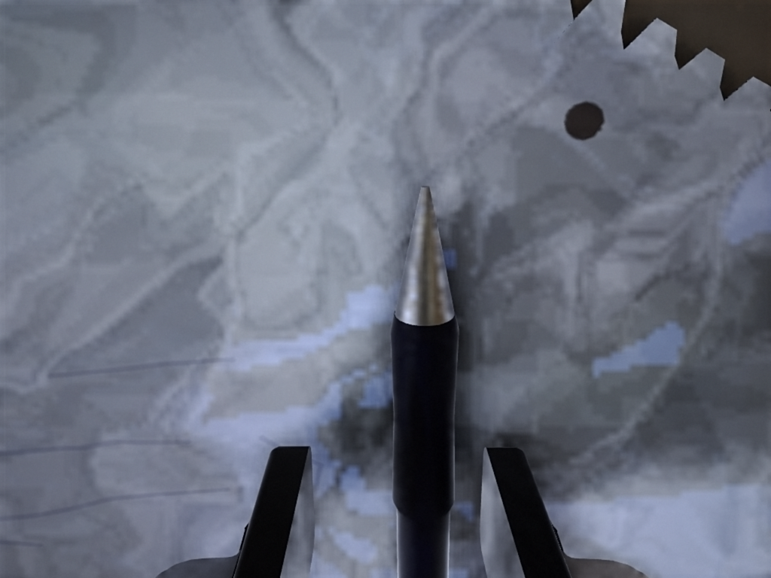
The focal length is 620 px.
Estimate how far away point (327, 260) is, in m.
0.10
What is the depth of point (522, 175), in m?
0.10
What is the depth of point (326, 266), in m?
0.10
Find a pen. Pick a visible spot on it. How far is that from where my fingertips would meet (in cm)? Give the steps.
Where the fingertips would meet: at (398, 488), depth ≈ 11.8 cm
Pen: at (414, 343), depth ≈ 9.7 cm
Forward = object depth - fingertip depth = 9.7 - 11.8 = -2.1 cm
Right of the fingertips ≈ 0.2 cm
Down from the fingertips ≈ -2.9 cm
Total distance = √(forward² + right² + down²) = √((-2.1)² + 0.2² + (-2.9)²) = 3.6 cm
